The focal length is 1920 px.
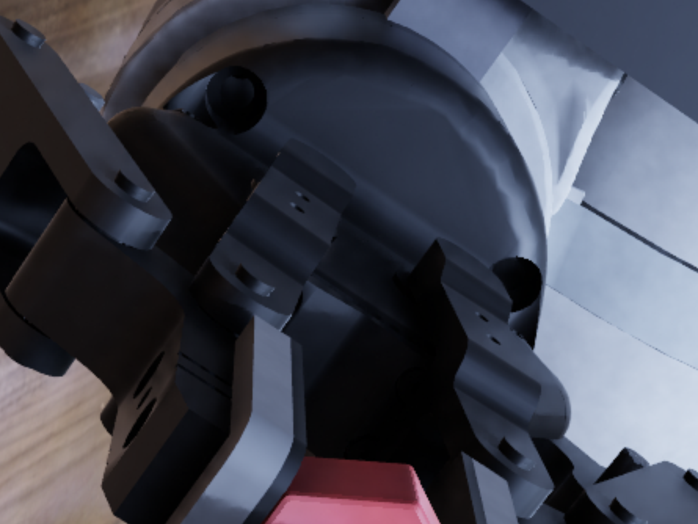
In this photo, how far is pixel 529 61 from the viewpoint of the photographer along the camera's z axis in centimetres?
35.8

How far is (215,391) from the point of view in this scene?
0.202 metres

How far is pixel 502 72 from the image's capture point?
355mm

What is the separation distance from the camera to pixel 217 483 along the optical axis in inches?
7.36

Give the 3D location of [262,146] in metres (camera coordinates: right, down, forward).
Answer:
(-0.014, -0.018, 0.305)

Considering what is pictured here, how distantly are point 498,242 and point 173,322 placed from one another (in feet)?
0.333

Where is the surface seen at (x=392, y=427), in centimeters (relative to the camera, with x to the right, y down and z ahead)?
(0.6, 2.2, 25.8)

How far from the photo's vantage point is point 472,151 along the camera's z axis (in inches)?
12.13

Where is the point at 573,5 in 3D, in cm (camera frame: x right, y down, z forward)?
(3.7, -4.2, 32.7)

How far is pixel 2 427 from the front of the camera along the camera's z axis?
0.632m

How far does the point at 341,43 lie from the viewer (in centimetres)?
30.7

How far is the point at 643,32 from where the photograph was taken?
0.328 metres

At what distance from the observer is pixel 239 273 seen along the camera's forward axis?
0.744 feet
